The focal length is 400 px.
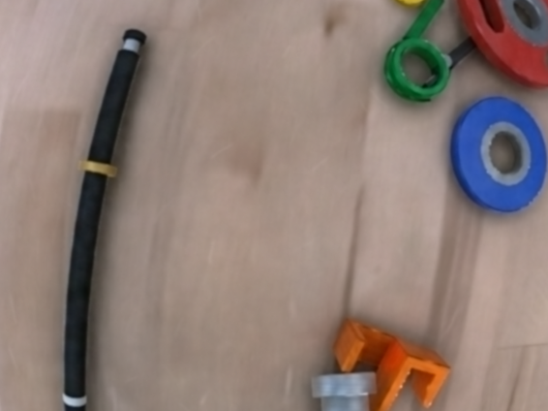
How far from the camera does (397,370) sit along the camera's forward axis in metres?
0.16

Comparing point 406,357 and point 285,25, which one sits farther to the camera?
point 285,25

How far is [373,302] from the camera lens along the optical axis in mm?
187

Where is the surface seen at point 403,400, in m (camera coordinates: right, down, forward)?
(0.068, 0.106, 0.187)

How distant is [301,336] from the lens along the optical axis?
18.4cm

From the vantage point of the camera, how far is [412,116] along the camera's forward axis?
0.621ft

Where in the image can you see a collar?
[448, 61]

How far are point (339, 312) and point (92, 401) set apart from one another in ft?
0.46

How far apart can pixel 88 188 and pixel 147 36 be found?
8.0cm

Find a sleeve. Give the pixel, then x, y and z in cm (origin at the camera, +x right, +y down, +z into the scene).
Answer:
(351, 402), at (3.2, 8.6, 15.6)

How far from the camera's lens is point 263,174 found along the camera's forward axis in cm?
18.4

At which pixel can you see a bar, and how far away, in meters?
[74,344], 0.159 meters

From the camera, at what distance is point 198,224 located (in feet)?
0.60

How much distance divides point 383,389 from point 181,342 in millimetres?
99

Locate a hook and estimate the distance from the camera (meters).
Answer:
(358, 348), 0.159 meters

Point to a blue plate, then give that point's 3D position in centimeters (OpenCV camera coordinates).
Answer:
(522, 184), at (13.3, -1.3, 18.4)

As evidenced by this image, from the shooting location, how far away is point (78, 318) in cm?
16.1

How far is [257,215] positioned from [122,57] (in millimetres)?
98

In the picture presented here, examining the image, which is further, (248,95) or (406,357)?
(248,95)

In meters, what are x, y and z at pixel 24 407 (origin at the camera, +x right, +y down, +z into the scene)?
(-0.145, 0.107, 0.173)

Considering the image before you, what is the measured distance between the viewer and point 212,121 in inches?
7.19
